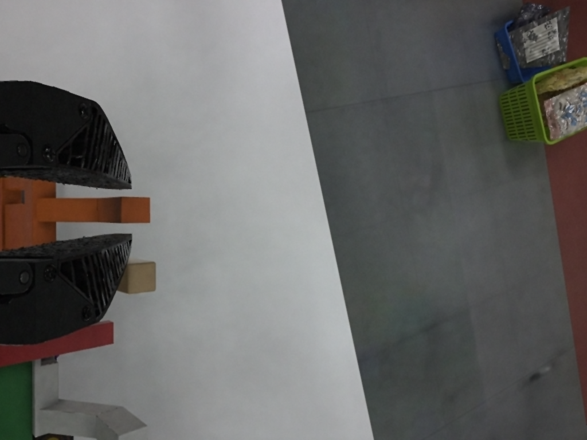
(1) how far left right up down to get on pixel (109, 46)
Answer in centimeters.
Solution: 8.9 centimeters left and 13.9 centimeters up
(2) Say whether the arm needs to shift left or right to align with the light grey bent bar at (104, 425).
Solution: left
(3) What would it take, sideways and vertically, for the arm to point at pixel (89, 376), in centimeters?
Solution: 10.4 centimeters left and 13.6 centimeters down
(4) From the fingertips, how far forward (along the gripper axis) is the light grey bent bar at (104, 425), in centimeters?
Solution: approximately 0.7 centimeters
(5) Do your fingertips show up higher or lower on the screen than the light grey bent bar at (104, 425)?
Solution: higher
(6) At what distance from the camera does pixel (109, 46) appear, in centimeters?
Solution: approximately 36.3 centimeters
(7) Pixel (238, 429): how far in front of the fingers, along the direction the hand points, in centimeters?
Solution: approximately 21.9 centimeters
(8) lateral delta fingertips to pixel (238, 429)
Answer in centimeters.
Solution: 0.8 centimeters right
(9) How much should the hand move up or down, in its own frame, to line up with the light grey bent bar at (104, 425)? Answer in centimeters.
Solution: 10.2 centimeters down
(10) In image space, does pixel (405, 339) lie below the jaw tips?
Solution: yes
